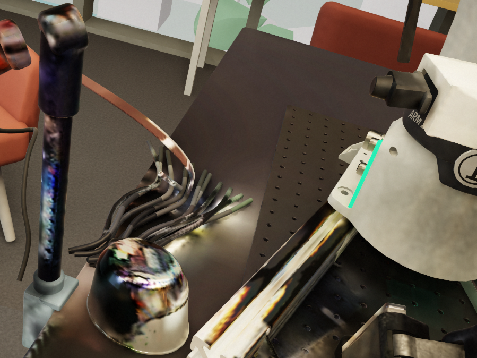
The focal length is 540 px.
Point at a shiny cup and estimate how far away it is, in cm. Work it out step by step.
Pixel: (129, 270)
Opposite edges: (128, 350), (157, 244)
Size in the image = sqrt((157 - 128)^2 + (350 - 244)^2) = 110 px
True size ≈ 8.5 cm
Depth = focal length * true size / size in the image = 540 * 8.5 / 110 = 41.7 cm
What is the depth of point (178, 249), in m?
0.532
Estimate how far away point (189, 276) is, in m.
0.504
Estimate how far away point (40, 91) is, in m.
0.342
